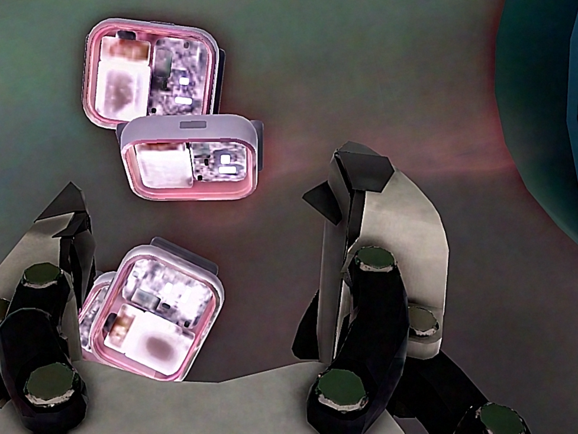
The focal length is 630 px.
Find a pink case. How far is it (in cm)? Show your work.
Location: (190, 157)
Opposite edges: (122, 158), (263, 156)
Span in pixels = sqrt((263 - 122)**2 + (158 - 156)**2) = 141 px
Actual span ~ 4.9 cm
Depth = focal length * actual span / span in pixels = 630 * 4.9 / 141 = 21.9 cm
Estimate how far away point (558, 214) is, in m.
0.20
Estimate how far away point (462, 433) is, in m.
0.10
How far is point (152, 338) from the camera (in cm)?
22.3
